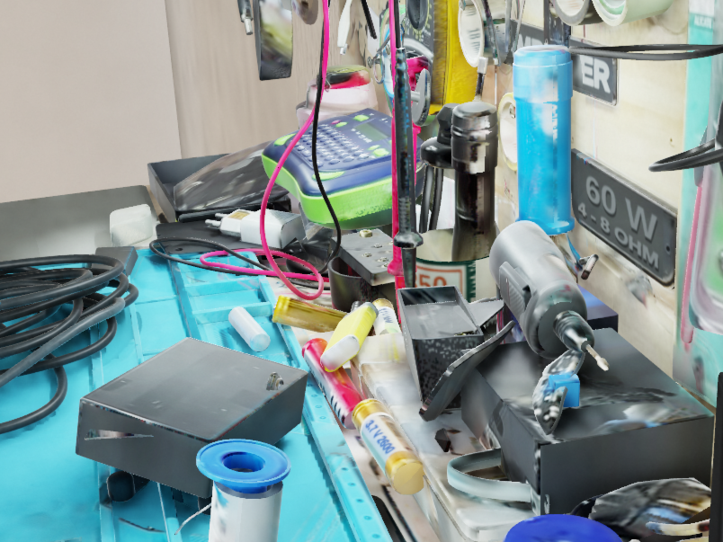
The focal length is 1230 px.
What's the distance from my viewpoint to the point at [468, 97]?
Options: 13 in | 49 in | 31 in | 20 in
Answer:
31 in
Judge whether the blue tube at [539, 116] lies more than 10 in away from the camera.
Options: No | Yes
Answer:
Yes
Which is the far one, the point at [437, 448] or the black audio cable at [33, 283]?
Options: the point at [437, 448] | the black audio cable at [33, 283]
Answer:
the black audio cable at [33, 283]
How far is the black audio cable at [33, 283] away from the point at [423, 52]?
Options: 25 in | 12 in
Answer:
12 in
Checking: how far is the point at [275, 172] from my camera right now?
Options: 61 in | 29 in
Answer:
29 in
